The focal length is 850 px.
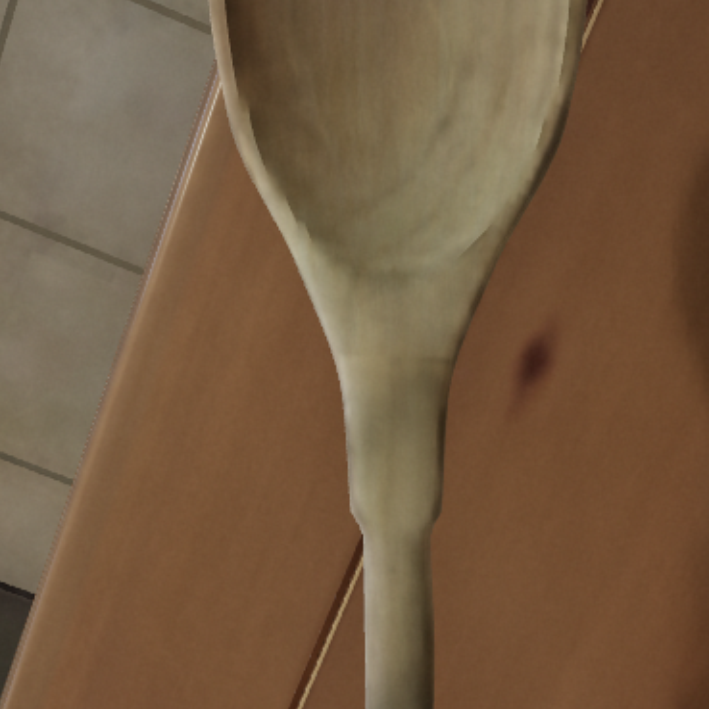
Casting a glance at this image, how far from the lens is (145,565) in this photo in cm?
25.4

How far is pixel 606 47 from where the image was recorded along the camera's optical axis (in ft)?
0.715

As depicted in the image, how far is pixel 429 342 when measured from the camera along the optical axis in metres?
0.131

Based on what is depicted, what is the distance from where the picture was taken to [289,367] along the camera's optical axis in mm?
240

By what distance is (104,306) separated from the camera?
1142mm

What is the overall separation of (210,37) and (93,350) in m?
0.428

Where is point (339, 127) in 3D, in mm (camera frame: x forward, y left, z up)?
(134, 2, 35)

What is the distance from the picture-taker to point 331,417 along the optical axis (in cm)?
24.2

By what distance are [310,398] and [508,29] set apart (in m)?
0.134

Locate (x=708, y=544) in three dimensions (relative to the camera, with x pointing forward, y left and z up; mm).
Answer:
(242, -104, -56)

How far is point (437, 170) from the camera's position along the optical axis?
133mm

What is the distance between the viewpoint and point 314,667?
257mm

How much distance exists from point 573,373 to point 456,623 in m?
0.083

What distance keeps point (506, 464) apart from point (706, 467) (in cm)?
5.8

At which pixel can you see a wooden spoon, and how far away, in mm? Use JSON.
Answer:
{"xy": [402, 193], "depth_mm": 133}
